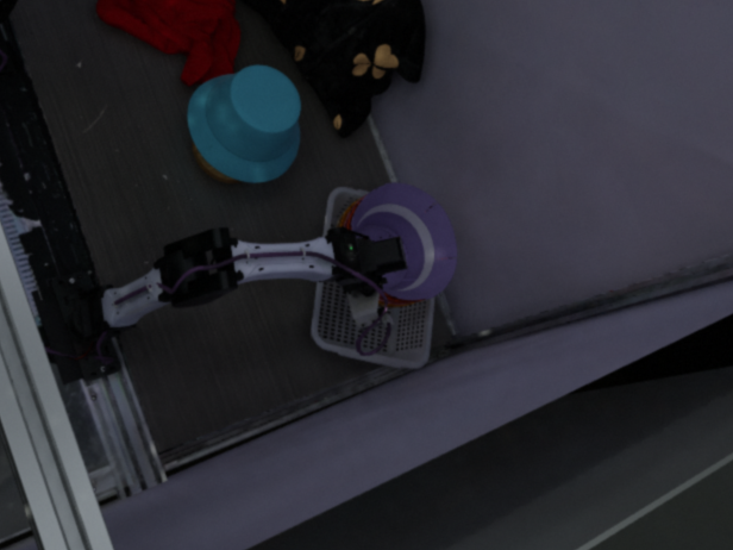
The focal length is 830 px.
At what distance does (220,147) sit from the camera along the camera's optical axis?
1547mm

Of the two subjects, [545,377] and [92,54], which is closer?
[545,377]

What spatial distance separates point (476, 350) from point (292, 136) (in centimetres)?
59.9

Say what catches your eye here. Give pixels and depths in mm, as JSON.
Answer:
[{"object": "white plastic bin", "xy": [401, 356], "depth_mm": 1745}, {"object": "turquoise hat", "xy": [262, 139], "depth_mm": 1520}]

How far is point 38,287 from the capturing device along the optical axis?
147.8 cm

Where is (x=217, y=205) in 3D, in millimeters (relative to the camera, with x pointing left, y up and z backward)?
(308, 143, -1685)

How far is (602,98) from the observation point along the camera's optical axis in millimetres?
1385

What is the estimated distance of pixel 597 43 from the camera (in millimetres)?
1361

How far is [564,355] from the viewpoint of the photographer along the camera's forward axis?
112.7 cm

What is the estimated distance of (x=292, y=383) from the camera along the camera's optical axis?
1665 mm

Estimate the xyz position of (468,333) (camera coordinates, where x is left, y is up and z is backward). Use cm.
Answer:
(-22.9, -13.3, -188.5)

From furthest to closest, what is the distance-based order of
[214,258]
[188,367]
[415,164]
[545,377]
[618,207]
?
[415,164], [188,367], [618,207], [214,258], [545,377]

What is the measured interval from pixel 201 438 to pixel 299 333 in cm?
28.7

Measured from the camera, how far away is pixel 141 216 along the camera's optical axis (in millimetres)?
1606

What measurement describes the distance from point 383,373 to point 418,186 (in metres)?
0.428

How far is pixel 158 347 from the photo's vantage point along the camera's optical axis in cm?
156.0

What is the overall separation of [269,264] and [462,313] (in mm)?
759

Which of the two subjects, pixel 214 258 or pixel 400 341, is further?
pixel 400 341
